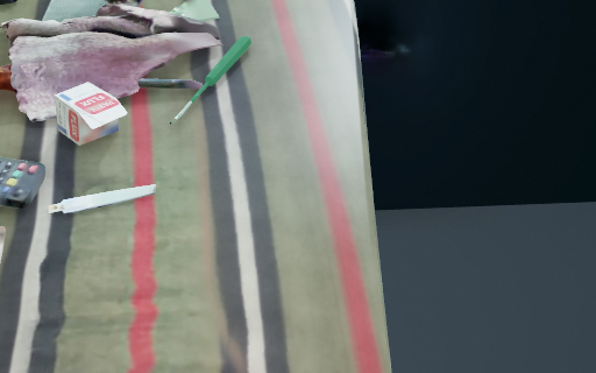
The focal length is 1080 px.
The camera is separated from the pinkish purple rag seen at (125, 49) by 0.899 meters.
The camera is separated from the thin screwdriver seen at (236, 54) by 0.922 meters.
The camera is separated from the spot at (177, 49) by 0.914 meters.
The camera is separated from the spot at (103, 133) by 0.829 meters.
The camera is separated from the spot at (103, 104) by 0.812 meters.
